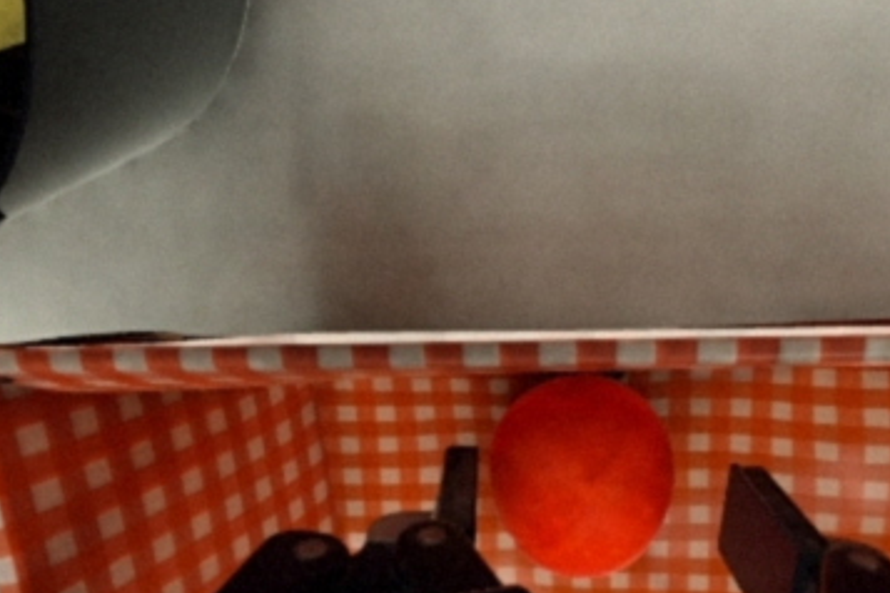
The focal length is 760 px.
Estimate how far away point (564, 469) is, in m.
0.157
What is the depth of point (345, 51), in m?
0.185
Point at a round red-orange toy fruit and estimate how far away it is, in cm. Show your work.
Pixel: (567, 464)
Opposite edges: (568, 376), (597, 577)
Size in pixels = sqrt((597 - 568)^2 + (577 - 376)^2) = 203 px
Actual size: about 4.5 cm
Distance = focal length * actual size / size in pixels = 760 * 4.5 / 203 = 16.8 cm
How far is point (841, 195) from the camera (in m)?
0.182
